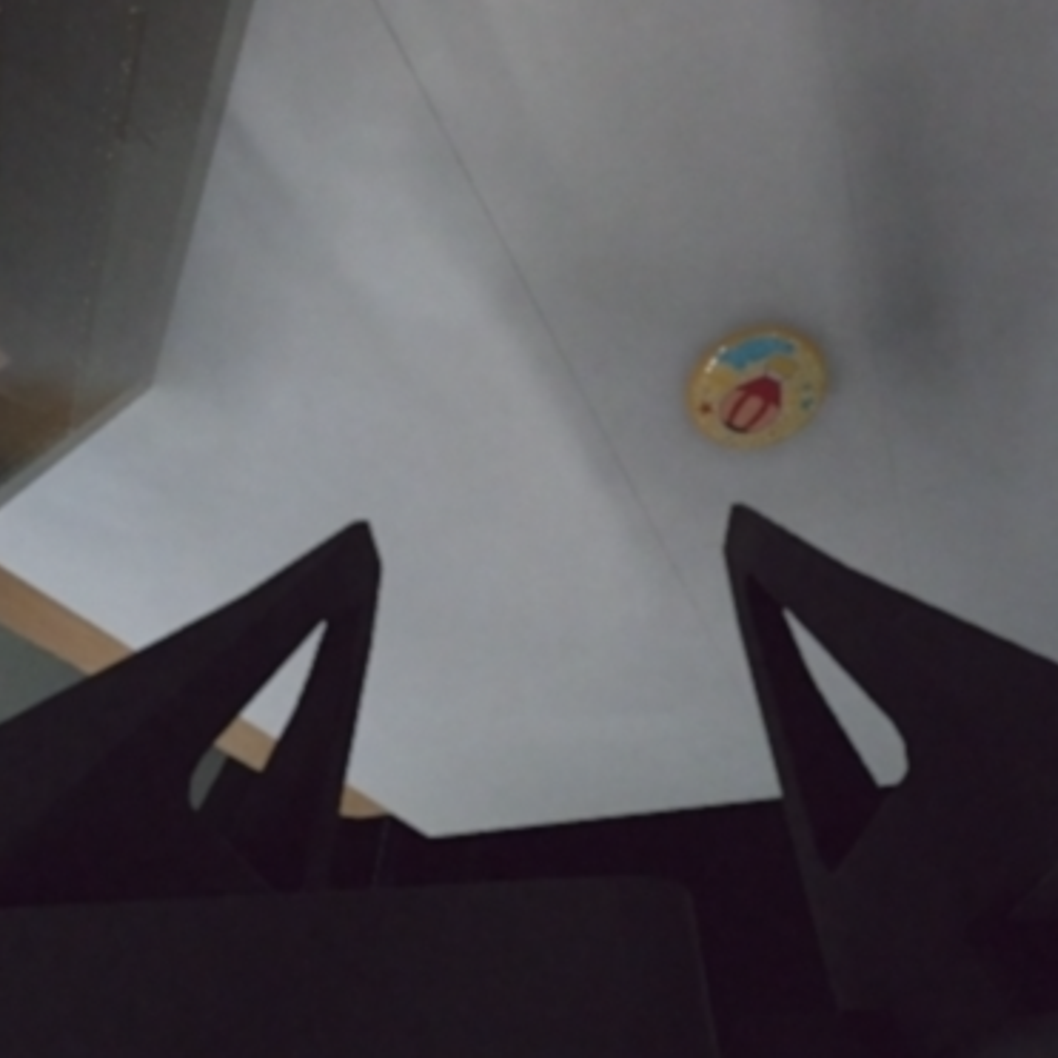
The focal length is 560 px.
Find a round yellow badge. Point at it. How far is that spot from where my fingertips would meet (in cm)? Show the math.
Where the fingertips would meet: at (551, 535), depth ≈ 12.0 cm
Round yellow badge: at (737, 380), depth ≈ 17.6 cm
Ahead = object depth - fingertip depth = 17.6 - 12.0 = 5.6 cm
Right of the fingertips ≈ 5.6 cm
Down from the fingertips ≈ -4.3 cm
Total distance = √(ahead² + right² + down²) = √(5.6² + 5.6² + (-4.3)²) = 9.0 cm
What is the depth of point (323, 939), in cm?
3.8
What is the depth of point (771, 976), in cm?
90.5
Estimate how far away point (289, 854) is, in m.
0.088
